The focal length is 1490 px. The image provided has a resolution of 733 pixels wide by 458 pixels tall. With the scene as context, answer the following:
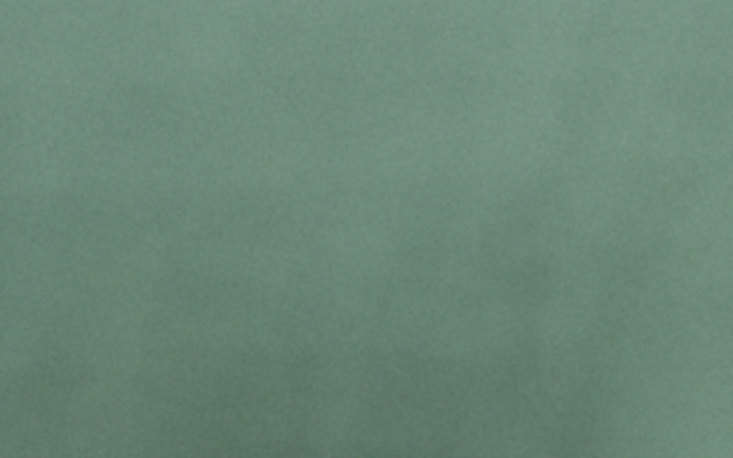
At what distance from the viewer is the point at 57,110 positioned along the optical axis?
58mm

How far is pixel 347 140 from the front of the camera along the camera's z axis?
0.06m

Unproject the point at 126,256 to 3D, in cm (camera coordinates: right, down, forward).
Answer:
(-0.9, 0.1, 5.9)

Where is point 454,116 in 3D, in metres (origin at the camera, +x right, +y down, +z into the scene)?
(0.003, -0.004, 0.057)

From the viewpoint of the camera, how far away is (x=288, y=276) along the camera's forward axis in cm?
5.9

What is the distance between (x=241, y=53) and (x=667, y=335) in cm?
2.0

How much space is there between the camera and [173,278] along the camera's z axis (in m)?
0.06

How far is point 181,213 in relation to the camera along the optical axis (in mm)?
59

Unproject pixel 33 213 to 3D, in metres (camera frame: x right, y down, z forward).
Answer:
(-0.013, -0.001, 0.059)

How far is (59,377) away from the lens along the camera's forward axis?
6.1 centimetres

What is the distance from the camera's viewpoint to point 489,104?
5.7cm

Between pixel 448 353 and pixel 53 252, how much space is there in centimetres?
1.6

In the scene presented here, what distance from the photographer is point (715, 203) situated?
5.7 centimetres

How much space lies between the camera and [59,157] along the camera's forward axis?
5.9cm

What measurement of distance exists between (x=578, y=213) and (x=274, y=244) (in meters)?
0.01
